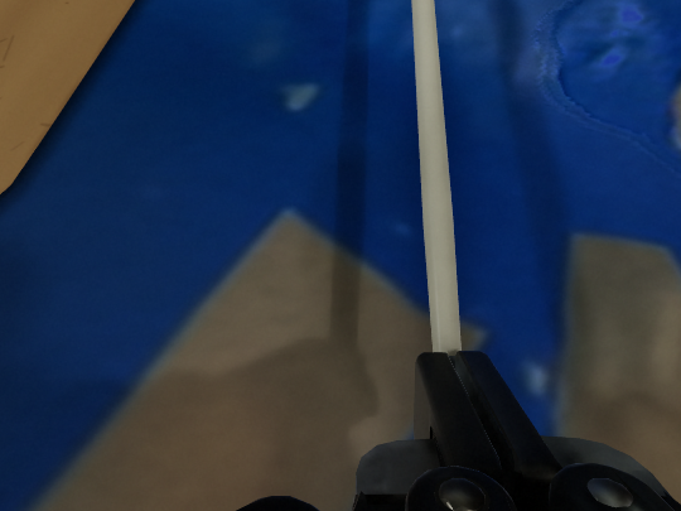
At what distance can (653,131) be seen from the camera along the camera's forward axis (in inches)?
5.48

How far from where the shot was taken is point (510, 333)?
0.398ft

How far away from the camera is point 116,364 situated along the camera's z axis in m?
0.12

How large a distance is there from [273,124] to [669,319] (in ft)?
0.45

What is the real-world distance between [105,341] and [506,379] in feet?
0.38

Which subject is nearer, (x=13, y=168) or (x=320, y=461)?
(x=320, y=461)

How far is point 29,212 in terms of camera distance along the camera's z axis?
0.454 feet

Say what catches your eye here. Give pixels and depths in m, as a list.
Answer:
- loose cream brush (429, 104): 0.110 m

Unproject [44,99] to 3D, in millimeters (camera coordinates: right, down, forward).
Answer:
(-99, -53, 148)

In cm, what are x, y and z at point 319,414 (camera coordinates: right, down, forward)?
(-0.5, 4.3, 11.7)

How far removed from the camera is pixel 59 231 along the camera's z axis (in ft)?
0.45

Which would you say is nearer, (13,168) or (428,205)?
(428,205)

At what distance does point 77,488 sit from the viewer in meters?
0.11

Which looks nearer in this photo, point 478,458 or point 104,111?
point 478,458

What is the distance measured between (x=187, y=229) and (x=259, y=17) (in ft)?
0.28

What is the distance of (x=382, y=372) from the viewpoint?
4.71 inches

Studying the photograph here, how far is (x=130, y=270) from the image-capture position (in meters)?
0.13

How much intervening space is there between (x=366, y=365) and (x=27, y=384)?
94mm
